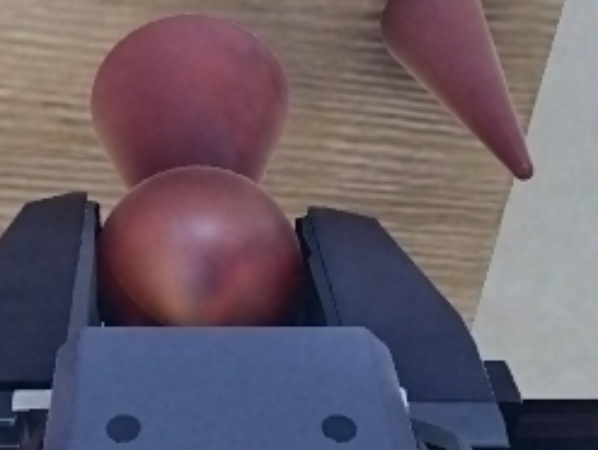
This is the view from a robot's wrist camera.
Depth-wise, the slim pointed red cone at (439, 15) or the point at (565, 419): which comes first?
Comparing the slim pointed red cone at (439, 15) with the point at (565, 419), the nearer to the camera is the point at (565, 419).
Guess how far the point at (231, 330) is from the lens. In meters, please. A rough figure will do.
The camera sees the point at (231, 330) at a depth of 0.09 m.
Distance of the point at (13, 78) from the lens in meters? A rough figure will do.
In this image, the depth of the point at (13, 78) is roughly 0.24 m.
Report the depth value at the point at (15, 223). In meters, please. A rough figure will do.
The camera sees the point at (15, 223) at a depth of 0.14 m.
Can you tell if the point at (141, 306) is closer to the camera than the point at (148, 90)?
yes
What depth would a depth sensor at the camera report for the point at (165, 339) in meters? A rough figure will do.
The distance between the lens and the point at (165, 339) is 0.08 m.
